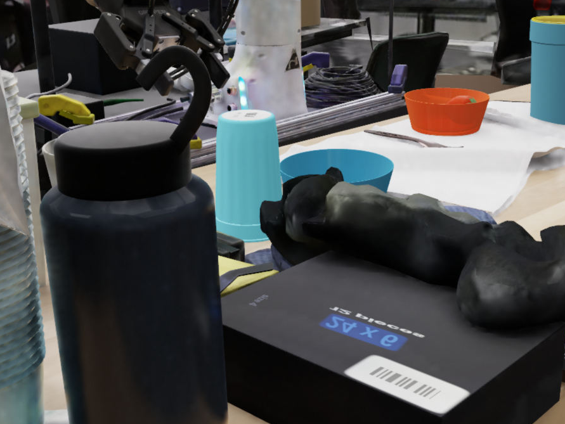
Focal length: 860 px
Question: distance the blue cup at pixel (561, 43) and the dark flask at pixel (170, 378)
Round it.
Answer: About 90 centimeters, straight-line.

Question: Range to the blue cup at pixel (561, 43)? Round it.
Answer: 115 centimeters from the camera.

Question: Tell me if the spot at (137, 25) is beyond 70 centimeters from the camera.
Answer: yes

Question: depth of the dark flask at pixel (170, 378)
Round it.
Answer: The depth is 42 centimeters.

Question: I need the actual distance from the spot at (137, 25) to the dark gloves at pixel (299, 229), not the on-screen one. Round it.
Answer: approx 39 centimeters

